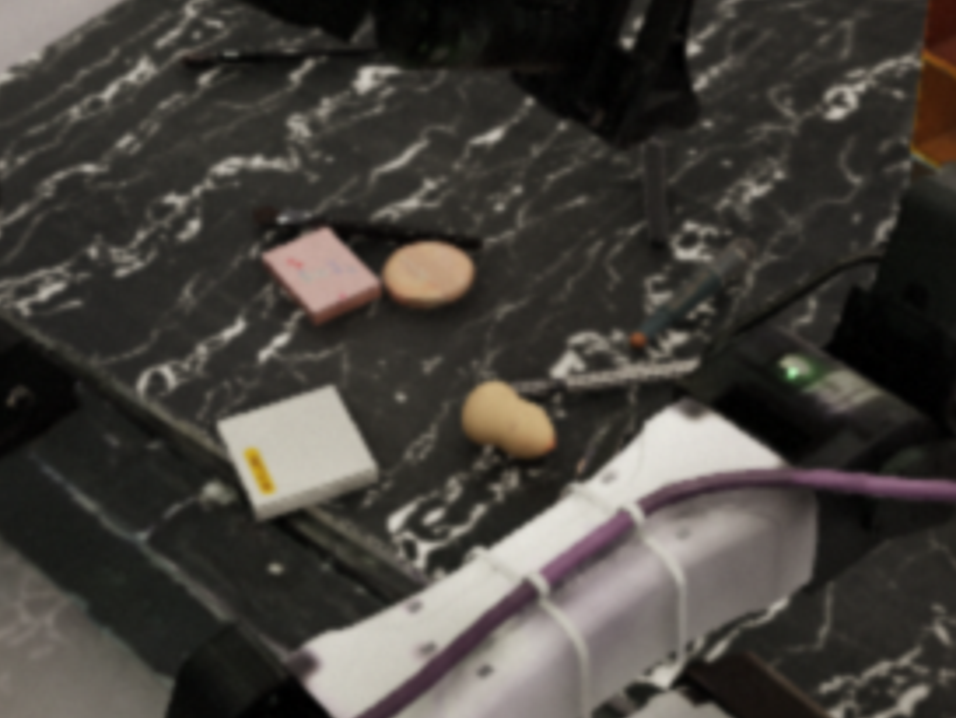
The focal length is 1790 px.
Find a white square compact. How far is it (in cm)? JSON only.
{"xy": [313, 446], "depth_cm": 106.5}
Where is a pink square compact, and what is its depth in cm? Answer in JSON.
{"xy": [330, 281], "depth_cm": 118.7}
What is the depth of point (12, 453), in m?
1.108
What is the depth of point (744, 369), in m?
0.628
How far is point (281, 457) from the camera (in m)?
1.061
